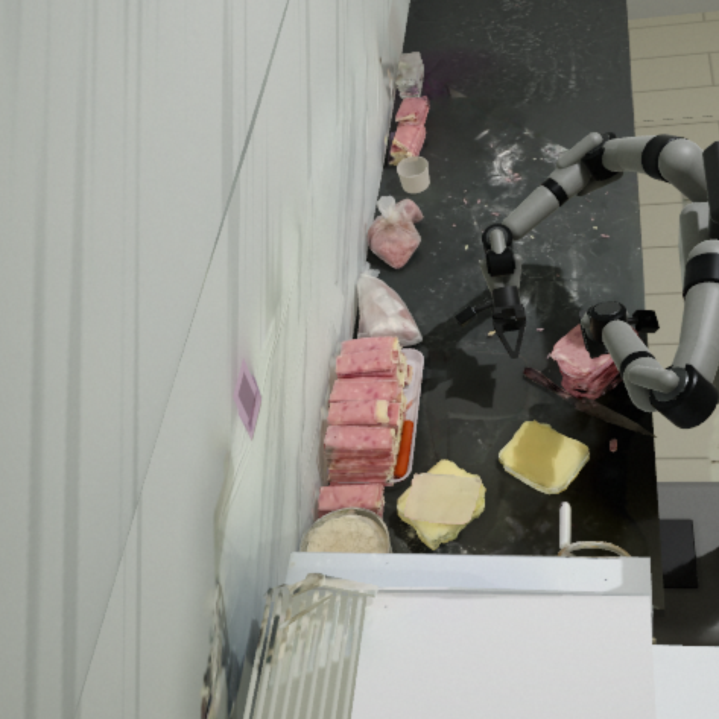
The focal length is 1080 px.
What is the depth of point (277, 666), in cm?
153.8
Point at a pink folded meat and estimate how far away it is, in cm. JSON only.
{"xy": [356, 415], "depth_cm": 218.1}
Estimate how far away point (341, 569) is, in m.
1.688
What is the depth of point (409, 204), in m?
2.676
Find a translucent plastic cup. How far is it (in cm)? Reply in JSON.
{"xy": [411, 181], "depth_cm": 278.1}
